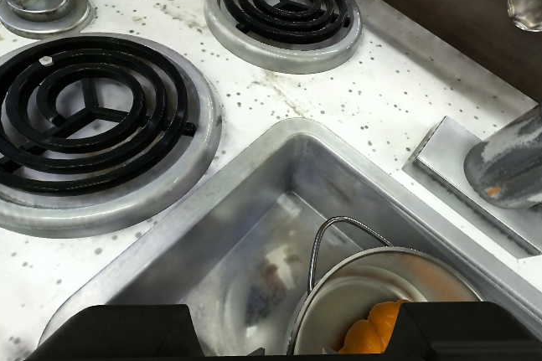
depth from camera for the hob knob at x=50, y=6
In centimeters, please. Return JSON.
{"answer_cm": 16.3}
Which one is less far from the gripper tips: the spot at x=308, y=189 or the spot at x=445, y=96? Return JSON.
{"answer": "spot at x=308, y=189"}
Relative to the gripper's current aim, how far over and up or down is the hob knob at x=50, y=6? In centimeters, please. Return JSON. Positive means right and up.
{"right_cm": -15.6, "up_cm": 19.3}
